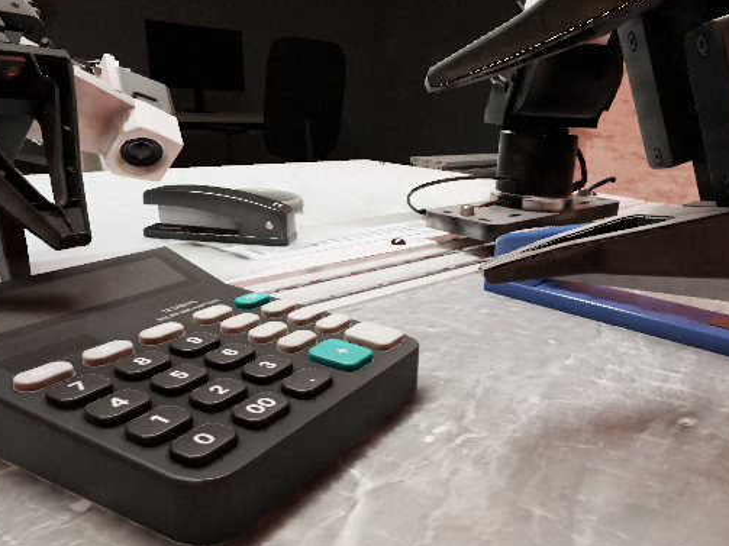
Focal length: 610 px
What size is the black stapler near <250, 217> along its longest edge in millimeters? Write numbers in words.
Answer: ninety-seven millimetres
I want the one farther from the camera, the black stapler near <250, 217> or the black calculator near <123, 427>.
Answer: the black stapler
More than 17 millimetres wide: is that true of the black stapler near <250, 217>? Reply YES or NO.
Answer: YES
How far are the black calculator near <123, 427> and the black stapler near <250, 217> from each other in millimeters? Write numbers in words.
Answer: two hundred eighty-four millimetres
